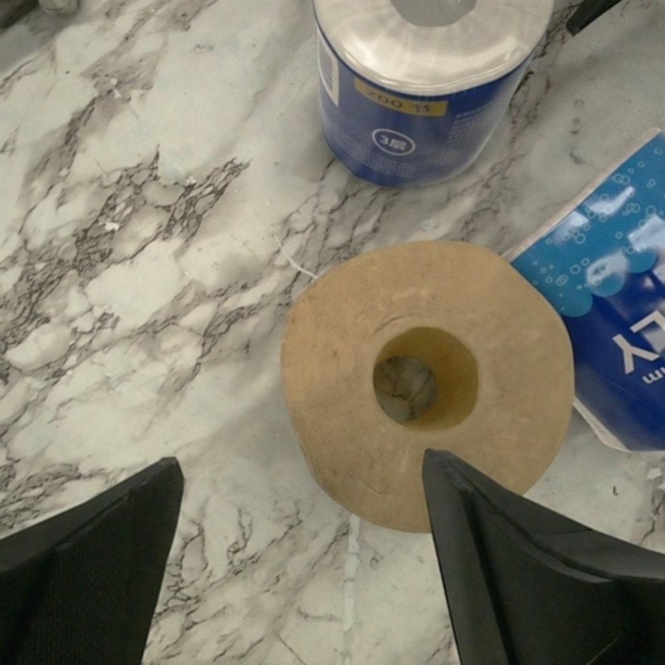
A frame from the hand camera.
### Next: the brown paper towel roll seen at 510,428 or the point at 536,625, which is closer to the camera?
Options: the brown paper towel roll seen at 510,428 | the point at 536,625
the point at 536,625

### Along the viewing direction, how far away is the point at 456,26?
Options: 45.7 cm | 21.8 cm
21.8 cm

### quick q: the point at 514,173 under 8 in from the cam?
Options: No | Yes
No

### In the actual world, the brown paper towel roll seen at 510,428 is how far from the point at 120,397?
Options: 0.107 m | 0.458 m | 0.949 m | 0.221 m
0.221 m

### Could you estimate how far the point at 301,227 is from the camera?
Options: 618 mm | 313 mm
313 mm

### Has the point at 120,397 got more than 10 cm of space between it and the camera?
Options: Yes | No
Yes

